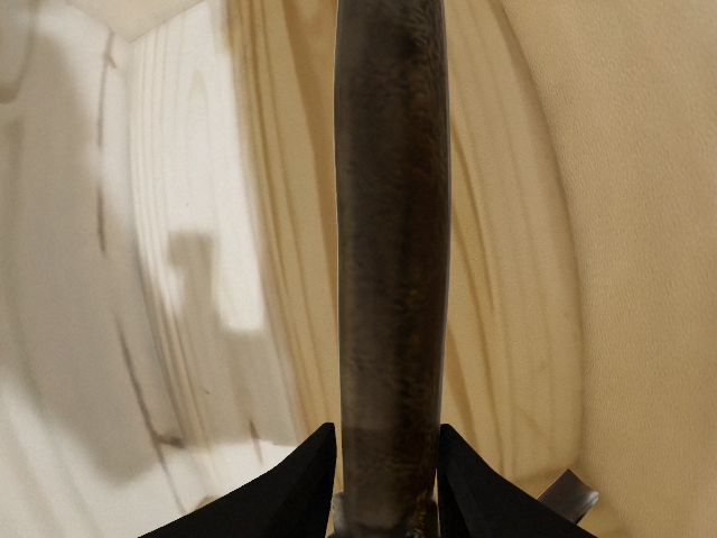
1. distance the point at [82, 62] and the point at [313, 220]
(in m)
Roughly 0.226m in a straight line.
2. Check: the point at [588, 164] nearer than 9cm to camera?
no
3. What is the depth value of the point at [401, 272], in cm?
Roughly 7.6cm from the viewpoint.
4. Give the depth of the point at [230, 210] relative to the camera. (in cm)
About 21.7cm from the camera.
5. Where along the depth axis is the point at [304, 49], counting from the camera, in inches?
I'd estimate 7.9in.
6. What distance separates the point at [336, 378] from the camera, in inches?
About 8.4in from the camera.
